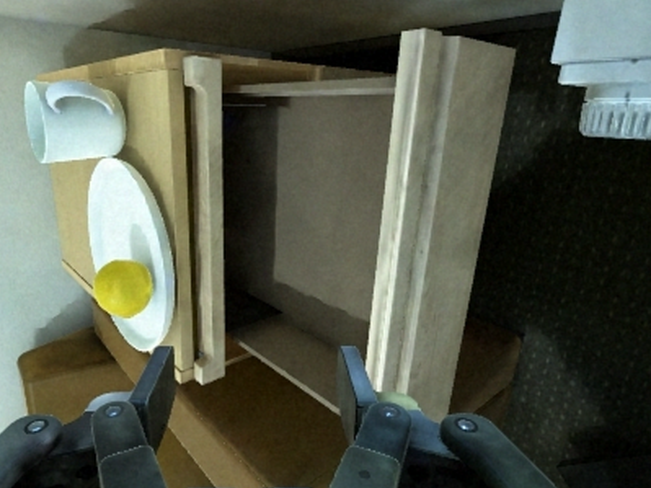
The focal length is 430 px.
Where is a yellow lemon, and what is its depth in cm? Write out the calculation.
Location: (129, 289)
Edge pixels: (123, 259), (123, 318)
Apparent size = 318 - 259 = 59 px
Physical size ≈ 7.2 cm
Distance = focal length * physical size / apparent size = 430 * 7.2 / 59 = 52.5 cm
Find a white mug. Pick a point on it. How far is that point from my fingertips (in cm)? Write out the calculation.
Where the fingertips would meet: pixel (255, 361), depth ≈ 17.0 cm
White mug: pixel (80, 111), depth ≈ 49.1 cm
Ahead = object depth - fingertip depth = 49.1 - 17.0 = 32.1 cm
Right of the fingertips ≈ -20.3 cm
Down from the fingertips ≈ -20.9 cm
Distance = sqrt(ahead^2 + right^2 + down^2) = sqrt(32.1^2 + (-20.3)^2 + (-20.9)^2) = 43.4 cm
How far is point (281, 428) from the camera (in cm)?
59.4
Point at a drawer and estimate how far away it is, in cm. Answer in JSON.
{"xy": [208, 98], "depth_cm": 45.0}
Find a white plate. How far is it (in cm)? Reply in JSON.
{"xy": [119, 226], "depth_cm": 60.9}
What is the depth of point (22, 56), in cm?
85.1
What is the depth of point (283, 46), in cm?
109.1
